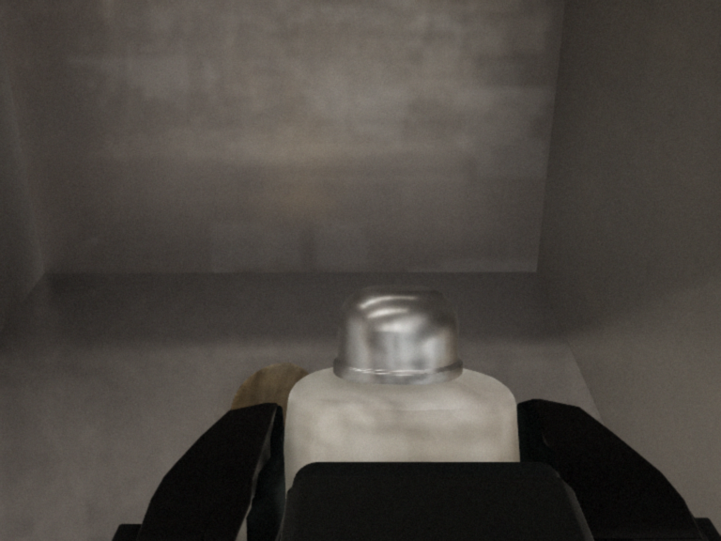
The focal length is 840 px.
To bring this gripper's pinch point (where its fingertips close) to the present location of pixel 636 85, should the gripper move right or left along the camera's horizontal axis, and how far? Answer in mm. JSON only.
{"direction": "right", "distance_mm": 78}

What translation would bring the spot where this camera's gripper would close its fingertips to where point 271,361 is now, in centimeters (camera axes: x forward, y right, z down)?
(17.1, -4.1, 0.2)

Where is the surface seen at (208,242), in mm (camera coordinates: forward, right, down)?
(388, -70, -13)

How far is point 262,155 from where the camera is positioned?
370 mm

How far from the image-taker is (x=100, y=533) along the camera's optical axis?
24.3cm

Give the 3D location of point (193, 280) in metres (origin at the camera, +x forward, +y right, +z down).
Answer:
(0.387, -0.077, 0.005)

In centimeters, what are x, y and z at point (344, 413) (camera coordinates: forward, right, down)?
(13.2, -0.3, 2.3)

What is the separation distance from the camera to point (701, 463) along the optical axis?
0.692 feet

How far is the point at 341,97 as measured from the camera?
35.9 cm

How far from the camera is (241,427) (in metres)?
0.141

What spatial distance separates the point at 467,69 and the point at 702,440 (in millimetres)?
197

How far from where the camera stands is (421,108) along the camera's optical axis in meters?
0.362

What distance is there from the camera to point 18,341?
0.338 meters

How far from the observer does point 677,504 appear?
115 millimetres

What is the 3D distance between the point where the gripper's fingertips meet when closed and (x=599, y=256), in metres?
0.166

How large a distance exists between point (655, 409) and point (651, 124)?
8.3 cm

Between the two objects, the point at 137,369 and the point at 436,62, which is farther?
the point at 436,62

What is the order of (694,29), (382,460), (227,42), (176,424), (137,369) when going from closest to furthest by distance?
(382,460) → (694,29) → (176,424) → (137,369) → (227,42)

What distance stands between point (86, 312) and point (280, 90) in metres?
0.126

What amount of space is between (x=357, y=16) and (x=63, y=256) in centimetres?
17.5

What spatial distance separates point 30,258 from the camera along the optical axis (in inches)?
14.83

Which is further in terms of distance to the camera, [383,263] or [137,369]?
[383,263]

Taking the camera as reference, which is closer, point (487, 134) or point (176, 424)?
point (176, 424)

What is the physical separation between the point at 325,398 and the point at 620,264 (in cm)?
16.5

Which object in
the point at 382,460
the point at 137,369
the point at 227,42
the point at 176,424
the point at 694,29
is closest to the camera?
the point at 382,460

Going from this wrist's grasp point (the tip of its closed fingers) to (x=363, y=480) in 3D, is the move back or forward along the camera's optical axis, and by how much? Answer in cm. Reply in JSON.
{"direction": "back", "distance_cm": 7.4}

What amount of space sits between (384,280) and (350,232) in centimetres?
2.7
